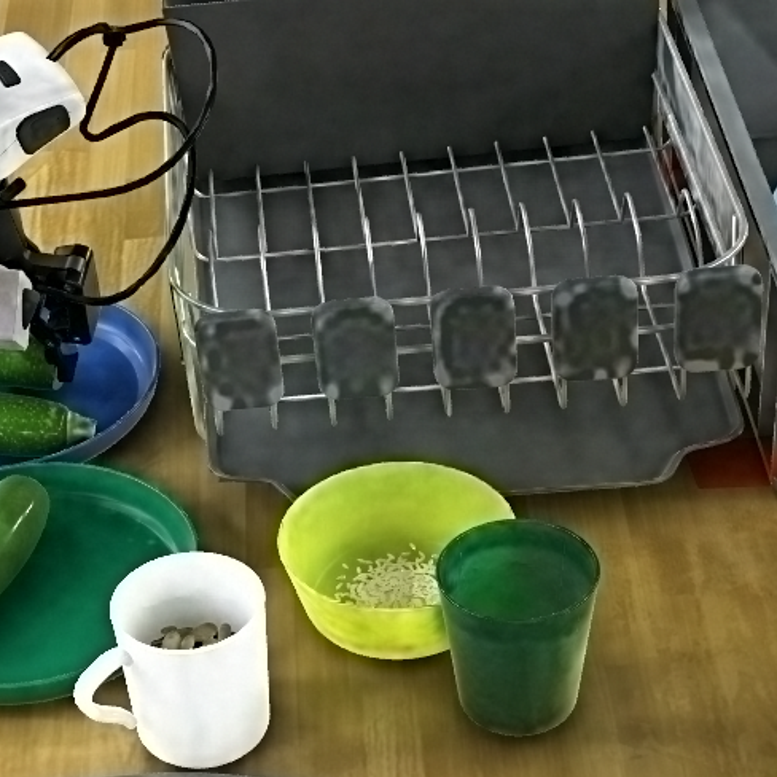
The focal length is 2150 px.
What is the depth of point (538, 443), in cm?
117.2
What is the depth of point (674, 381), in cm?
114.8
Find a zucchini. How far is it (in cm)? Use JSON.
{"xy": [8, 416], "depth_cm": 122.7}
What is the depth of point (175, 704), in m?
1.01
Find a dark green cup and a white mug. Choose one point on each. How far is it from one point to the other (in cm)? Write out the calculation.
Dark green cup: at (494, 577), depth: about 104.5 cm
White mug: at (177, 687), depth: about 100.0 cm
Gap in the image plane: about 16.2 cm
Depth gap = 104.5 - 100.0 = 4.5 cm
Total distance = sqrt(gap in the image plane^2 + depth gap^2) = sqrt(16.2^2 + 4.5^2) = 16.8 cm
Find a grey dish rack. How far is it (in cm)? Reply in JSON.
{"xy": [339, 355], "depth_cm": 111.0}
